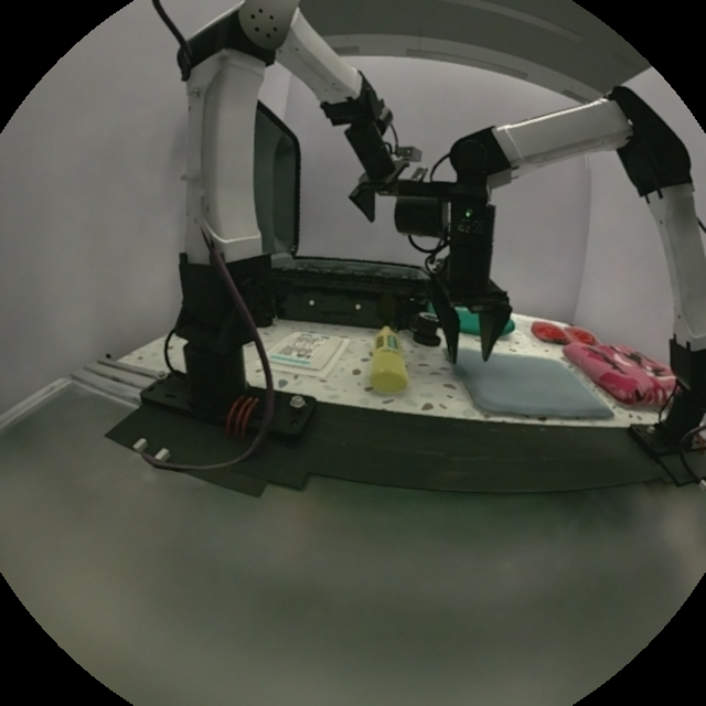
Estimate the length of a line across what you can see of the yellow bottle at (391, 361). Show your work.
Actual size ≈ 4.0 cm
Edge pixels: (372, 361), (403, 361)
Size in the image = 403 - 372 = 31 px
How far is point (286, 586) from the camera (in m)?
0.117
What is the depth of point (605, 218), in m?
0.651
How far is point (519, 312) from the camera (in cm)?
92.5
